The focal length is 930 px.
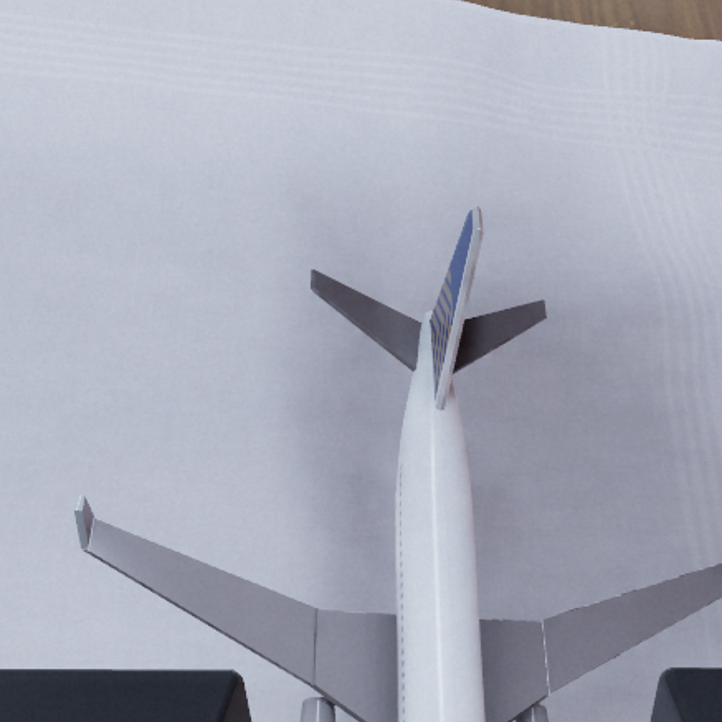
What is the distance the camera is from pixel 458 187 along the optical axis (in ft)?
1.175

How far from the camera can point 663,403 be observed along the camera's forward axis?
0.321 m

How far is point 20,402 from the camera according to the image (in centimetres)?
28.4

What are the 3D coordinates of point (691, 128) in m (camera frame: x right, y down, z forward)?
(0.142, -0.099, 0.395)

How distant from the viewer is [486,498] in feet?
0.959

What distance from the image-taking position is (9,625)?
0.252 m

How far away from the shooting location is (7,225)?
1.032 ft

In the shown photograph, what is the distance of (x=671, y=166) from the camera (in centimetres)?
38.3

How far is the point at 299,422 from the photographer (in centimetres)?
29.6

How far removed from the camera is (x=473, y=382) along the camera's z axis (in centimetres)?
31.4
